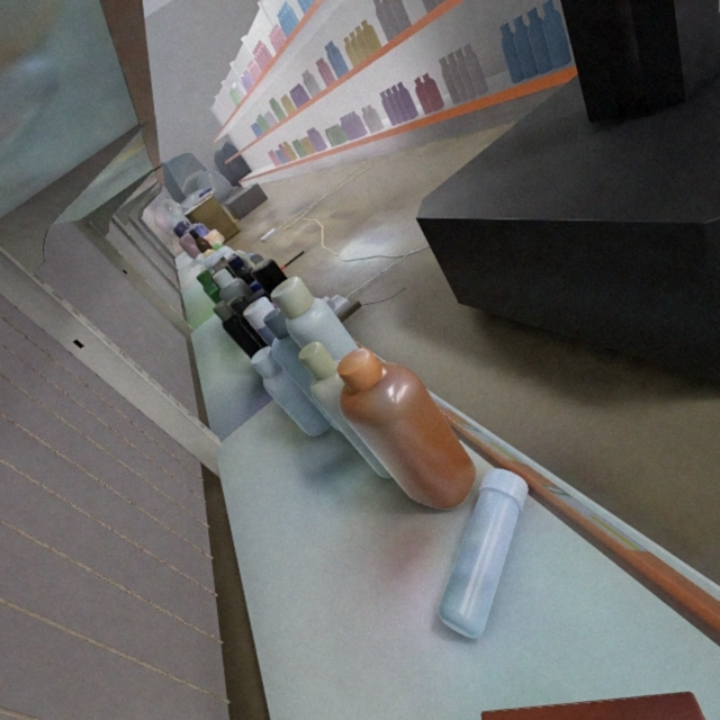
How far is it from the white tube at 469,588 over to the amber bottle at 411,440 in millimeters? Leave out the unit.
133

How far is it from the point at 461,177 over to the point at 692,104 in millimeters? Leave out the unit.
360

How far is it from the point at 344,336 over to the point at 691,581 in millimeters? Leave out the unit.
399

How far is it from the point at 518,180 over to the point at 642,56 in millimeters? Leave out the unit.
204

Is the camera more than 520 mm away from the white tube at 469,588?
no

